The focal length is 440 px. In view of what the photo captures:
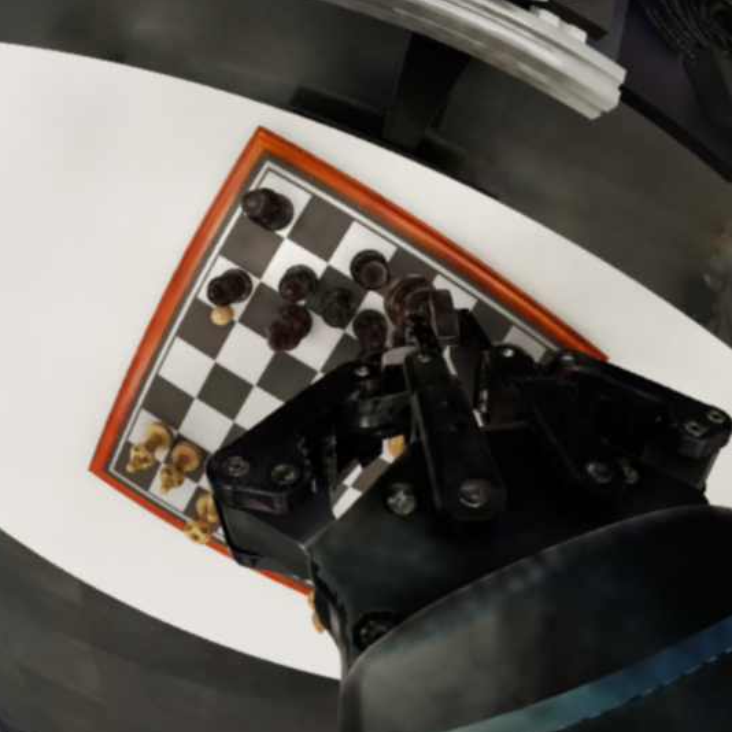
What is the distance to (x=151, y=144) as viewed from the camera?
31.5 cm

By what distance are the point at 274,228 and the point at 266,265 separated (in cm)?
3.1

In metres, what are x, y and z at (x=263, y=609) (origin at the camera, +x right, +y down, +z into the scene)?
(-0.112, 0.284, 0.447)

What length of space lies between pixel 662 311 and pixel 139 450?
504 mm

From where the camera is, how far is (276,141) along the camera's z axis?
30.6cm

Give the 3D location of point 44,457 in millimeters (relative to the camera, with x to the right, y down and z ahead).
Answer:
(-352, 110, 389)

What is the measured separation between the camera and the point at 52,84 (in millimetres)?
288

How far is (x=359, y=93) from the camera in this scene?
954mm

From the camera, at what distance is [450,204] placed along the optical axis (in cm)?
34.3

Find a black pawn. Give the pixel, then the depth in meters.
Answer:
(342, 300), 0.293 meters

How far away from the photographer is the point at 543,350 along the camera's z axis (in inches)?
14.16

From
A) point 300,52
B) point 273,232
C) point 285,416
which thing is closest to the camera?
point 285,416

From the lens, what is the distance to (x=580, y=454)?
80 mm

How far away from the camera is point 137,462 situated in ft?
1.013

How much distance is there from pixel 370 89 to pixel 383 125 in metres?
0.154

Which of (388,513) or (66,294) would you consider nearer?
(388,513)

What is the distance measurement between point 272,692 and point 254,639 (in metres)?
1.517

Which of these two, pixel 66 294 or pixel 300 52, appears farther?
pixel 300 52
